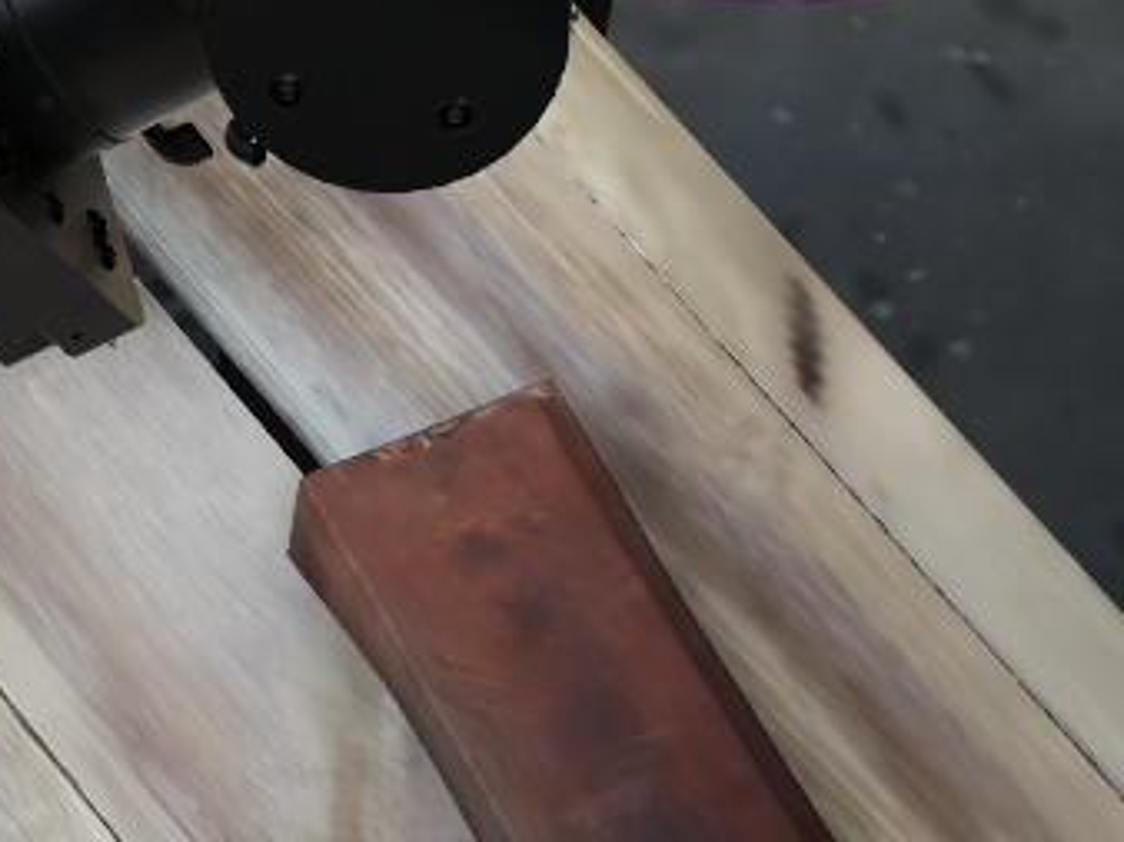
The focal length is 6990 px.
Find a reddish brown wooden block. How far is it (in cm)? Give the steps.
Position in the image: (460, 590)
Endpoints: (422, 748), (677, 591)
Size in the image = √((677 − 422)² + (748 − 591)²) = 299 px
Actual size ≈ 5.0 cm
Depth = focal length × actual size ÷ size in the image = 6990 × 5.0 ÷ 299 = 116.9 cm
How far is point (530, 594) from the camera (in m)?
1.18
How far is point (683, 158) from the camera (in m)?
1.26
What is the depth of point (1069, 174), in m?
2.73
